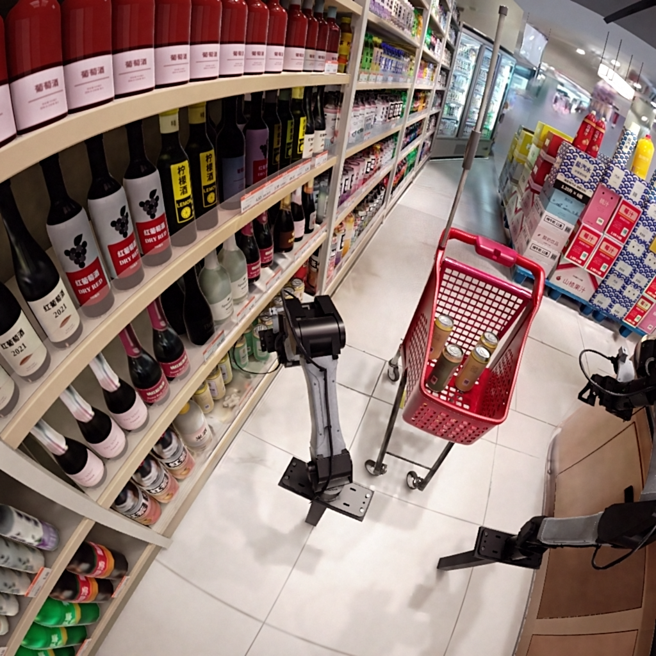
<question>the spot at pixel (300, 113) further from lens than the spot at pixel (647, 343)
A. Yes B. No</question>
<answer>A.</answer>
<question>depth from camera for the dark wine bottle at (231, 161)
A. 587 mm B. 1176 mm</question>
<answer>A.</answer>
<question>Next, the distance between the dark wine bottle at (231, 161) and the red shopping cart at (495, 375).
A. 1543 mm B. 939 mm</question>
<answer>B.</answer>
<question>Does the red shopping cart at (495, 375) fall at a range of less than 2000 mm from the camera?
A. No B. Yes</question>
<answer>B.</answer>
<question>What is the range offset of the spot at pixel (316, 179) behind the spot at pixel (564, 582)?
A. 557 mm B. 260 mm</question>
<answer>A.</answer>
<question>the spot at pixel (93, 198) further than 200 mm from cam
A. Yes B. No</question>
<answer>A.</answer>
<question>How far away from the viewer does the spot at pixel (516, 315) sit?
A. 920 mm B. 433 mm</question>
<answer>A.</answer>
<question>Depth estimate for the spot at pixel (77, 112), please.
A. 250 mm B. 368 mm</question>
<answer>A.</answer>
